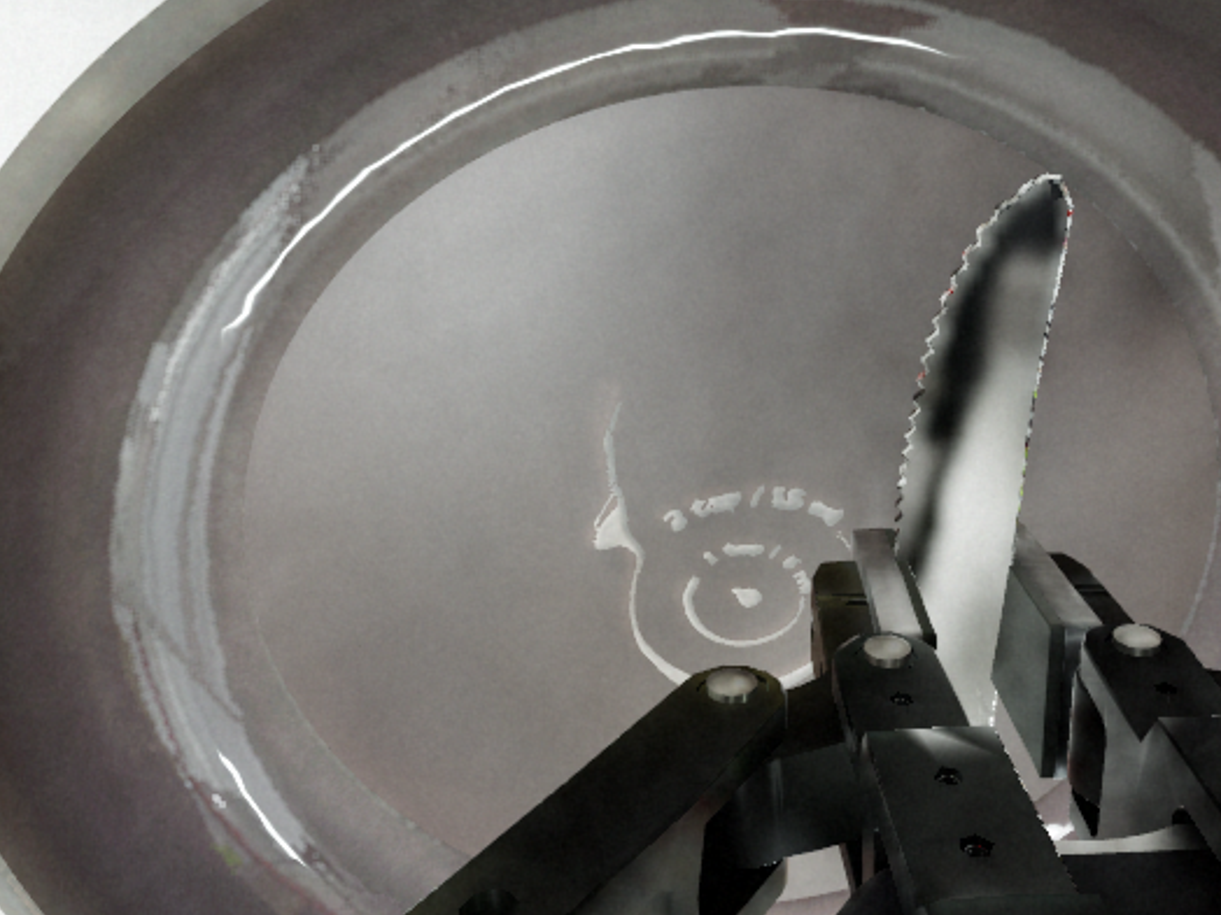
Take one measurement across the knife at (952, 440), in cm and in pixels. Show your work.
Actual size ≈ 1.5 cm
Endpoints: (906, 433), (1027, 452)
Size in pixels = √((1027 − 906)² + (452 − 433)²) = 122 px
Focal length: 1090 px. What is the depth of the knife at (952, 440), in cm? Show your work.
Distance = focal length × actual size ÷ size in pixels = 1090 × 1.5 ÷ 122 = 13.4 cm
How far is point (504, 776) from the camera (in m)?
0.28
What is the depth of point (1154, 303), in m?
0.23
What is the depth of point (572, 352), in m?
0.22
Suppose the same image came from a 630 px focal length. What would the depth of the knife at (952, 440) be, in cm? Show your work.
Distance = focal length × actual size ÷ size in pixels = 630 × 1.5 ÷ 122 = 7.7 cm
